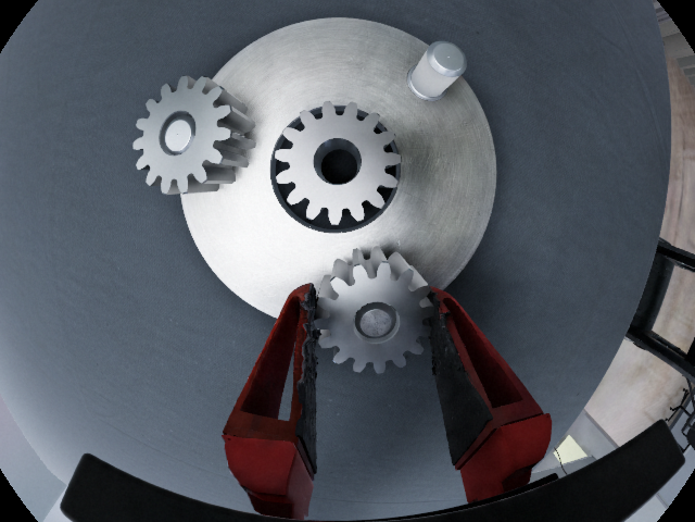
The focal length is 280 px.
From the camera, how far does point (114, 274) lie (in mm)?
123

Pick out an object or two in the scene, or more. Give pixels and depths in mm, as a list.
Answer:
- gear (397, 283): 87 mm

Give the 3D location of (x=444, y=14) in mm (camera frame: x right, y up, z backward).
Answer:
(46, 117, -90)

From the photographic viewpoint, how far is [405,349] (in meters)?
0.093

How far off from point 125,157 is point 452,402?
0.578ft

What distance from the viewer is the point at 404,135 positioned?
0.100 m

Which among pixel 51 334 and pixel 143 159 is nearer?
pixel 143 159

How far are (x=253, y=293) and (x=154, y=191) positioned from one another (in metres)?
0.072

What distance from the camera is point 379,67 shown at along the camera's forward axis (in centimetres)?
9.2

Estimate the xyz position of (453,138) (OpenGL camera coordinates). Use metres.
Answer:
(0.043, 0.049, -0.100)

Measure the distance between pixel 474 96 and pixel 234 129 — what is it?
97 millimetres

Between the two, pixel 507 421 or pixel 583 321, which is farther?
pixel 583 321

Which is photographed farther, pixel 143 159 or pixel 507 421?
pixel 143 159

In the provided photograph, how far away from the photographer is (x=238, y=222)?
0.108 meters

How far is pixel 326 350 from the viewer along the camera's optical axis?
133 millimetres

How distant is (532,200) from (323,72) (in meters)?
0.112

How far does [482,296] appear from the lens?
12.6cm

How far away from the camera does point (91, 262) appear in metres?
0.121
